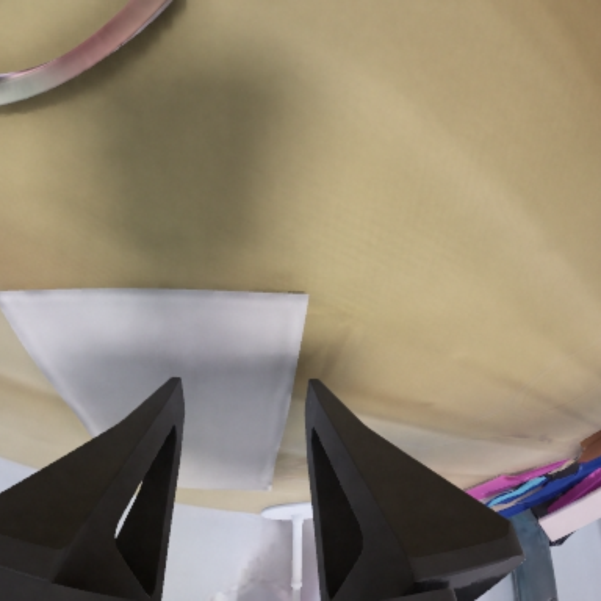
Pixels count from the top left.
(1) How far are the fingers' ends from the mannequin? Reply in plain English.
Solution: Looks like 22.1 cm.
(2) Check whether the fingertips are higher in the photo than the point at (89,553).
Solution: Yes.
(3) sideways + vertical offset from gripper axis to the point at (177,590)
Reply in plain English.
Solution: To line the gripper up with the point at (177,590) in its own frame, it should move 5.3 cm left and 23.0 cm down.
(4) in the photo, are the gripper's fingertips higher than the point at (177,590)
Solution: Yes.
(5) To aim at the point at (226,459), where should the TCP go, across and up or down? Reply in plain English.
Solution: Needs 1.0 cm left and 7.8 cm down to point at the point at (226,459).
